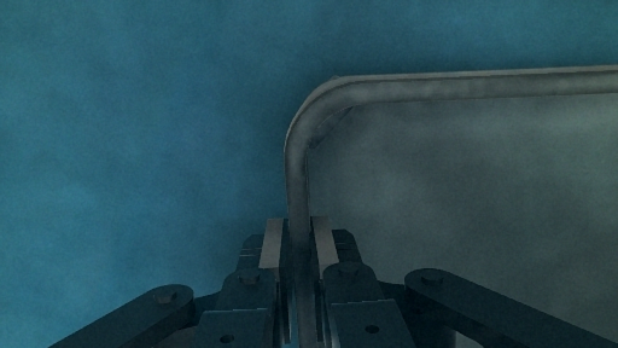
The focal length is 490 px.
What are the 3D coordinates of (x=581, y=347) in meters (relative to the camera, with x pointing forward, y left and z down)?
(0.083, -0.047, 0.030)

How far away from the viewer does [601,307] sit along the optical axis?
19.6 centimetres

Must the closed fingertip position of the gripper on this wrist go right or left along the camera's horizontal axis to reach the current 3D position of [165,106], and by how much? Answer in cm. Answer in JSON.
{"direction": "left", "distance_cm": 4.6}

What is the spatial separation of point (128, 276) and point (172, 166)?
50 mm

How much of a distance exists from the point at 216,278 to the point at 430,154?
0.310 feet

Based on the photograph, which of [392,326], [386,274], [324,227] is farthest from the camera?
[386,274]

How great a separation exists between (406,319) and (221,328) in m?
0.042

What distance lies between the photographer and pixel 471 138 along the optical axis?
169 millimetres

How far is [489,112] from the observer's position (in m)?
0.166

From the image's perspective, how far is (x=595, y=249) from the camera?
0.186 meters

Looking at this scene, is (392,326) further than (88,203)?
No

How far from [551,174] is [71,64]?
0.170 meters

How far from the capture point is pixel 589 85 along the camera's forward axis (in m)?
0.127

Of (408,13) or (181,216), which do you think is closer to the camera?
(408,13)

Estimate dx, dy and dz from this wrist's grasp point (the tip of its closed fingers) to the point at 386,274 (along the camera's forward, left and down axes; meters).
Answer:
(0.034, -0.033, 0.014)

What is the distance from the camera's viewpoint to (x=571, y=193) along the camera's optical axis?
178 mm

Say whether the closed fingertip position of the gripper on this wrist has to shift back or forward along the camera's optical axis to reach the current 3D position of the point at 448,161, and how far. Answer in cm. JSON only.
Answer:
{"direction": "forward", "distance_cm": 1.9}

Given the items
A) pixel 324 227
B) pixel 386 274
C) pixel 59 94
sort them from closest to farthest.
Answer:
pixel 324 227 < pixel 59 94 < pixel 386 274

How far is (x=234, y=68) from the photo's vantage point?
163 millimetres

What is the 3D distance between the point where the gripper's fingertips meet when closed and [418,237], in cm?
5.3

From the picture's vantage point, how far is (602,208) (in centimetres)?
18.0

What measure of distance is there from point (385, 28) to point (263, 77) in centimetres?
4.4

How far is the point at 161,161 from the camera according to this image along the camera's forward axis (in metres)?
0.173

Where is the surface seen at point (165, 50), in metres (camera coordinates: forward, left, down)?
(0.160, 0.047, -0.041)

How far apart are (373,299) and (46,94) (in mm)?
131

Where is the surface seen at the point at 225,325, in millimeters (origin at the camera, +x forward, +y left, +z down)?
(87, 15, 27)

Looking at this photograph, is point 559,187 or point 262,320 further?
point 559,187
